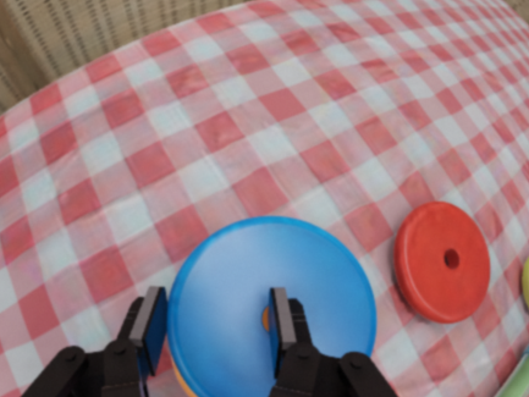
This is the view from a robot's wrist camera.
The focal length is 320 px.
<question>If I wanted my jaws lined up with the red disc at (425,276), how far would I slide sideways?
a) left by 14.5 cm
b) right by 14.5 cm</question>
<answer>b</answer>
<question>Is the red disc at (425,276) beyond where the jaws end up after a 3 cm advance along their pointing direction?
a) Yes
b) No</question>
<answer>a</answer>
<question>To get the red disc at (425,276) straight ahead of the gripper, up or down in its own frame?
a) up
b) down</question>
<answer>b</answer>
